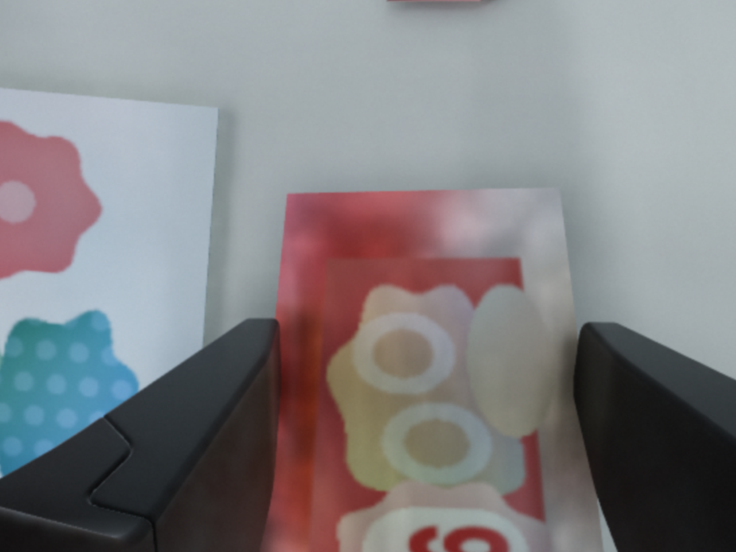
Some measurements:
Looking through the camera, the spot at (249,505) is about 89 millimeters away.
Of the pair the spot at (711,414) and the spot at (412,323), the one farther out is the spot at (412,323).
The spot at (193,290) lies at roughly 139 millimeters from the camera.
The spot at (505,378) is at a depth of 110 millimeters.
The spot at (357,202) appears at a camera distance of 111 millimeters.
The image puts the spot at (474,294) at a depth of 110 millimeters.
